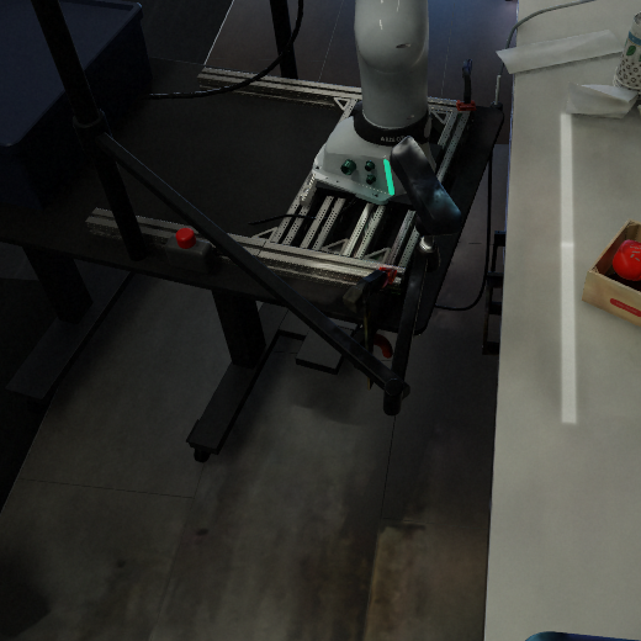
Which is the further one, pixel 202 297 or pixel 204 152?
pixel 202 297

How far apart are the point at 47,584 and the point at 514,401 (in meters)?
1.309

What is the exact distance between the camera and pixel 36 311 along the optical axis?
2.545 m

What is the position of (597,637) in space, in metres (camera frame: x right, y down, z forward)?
(0.168, 0.193, 0.522)

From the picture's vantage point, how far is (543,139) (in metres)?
1.501

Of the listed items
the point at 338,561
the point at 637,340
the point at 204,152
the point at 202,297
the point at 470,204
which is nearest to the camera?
the point at 637,340

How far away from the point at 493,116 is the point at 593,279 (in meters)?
0.605

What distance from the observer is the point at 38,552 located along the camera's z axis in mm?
2045

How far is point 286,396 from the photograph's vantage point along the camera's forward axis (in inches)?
88.89

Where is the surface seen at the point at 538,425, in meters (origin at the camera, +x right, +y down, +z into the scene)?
(0.288, 0.139, 1.133)

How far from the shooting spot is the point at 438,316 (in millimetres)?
2379

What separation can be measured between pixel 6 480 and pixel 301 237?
3.744ft

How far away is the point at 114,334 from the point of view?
2.454 m

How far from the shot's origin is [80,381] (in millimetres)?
2358

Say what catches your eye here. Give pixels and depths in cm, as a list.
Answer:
- red toy [626,257]: 121.9 cm
- paper sheet [557,54]: 164.4 cm
- white folded napkin [591,96]: 149.4 cm

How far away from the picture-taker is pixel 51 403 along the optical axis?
2.319m

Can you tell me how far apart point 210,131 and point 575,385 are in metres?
0.955

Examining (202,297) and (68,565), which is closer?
(68,565)
